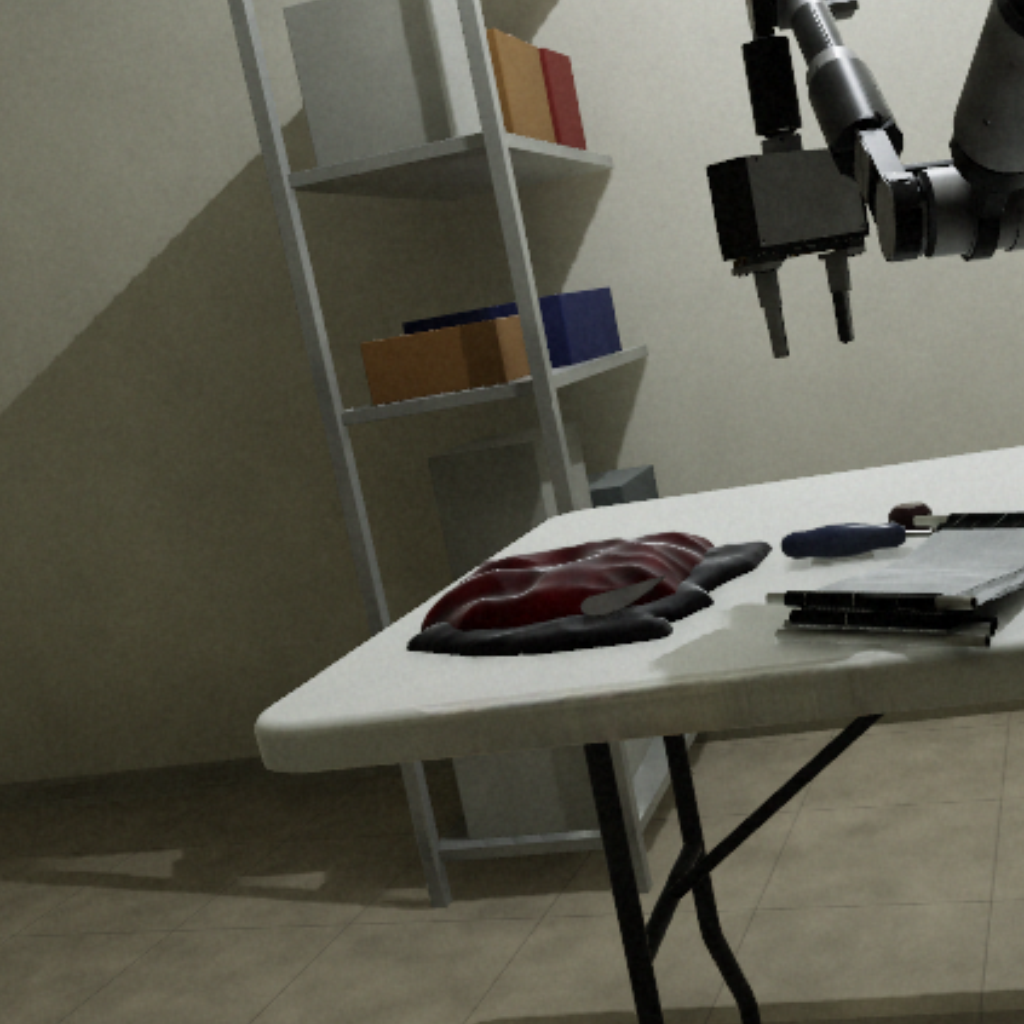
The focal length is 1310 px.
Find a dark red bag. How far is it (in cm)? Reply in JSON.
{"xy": [587, 594], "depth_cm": 118.3}
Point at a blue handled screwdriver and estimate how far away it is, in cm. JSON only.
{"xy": [875, 536], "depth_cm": 124.9}
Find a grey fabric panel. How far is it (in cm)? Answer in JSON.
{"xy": [945, 560], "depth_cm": 109.9}
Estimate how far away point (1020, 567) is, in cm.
103.4
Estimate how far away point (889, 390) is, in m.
2.888
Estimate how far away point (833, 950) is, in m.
2.073
